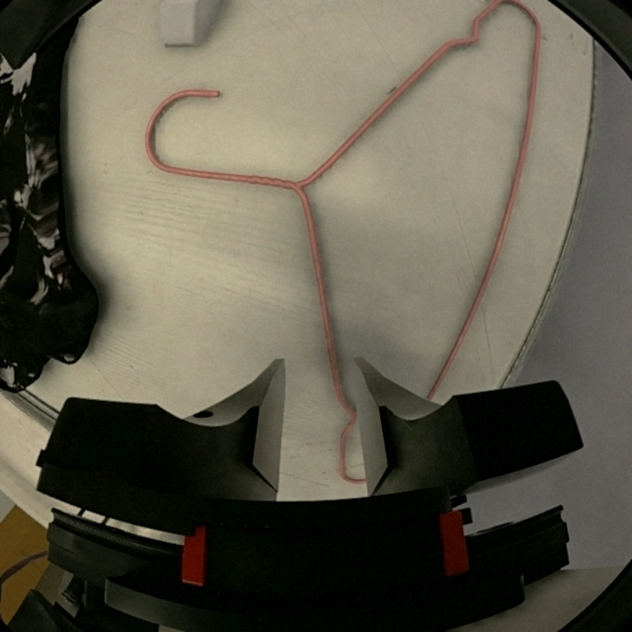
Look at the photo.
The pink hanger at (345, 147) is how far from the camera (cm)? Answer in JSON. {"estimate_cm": 14.3}
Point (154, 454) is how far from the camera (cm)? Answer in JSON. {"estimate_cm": 3.5}
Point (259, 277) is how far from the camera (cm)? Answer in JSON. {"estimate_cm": 17.3}
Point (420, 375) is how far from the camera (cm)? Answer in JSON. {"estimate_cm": 18.9}
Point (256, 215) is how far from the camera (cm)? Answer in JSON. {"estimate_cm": 16.1}
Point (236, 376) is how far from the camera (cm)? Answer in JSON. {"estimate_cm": 19.5}
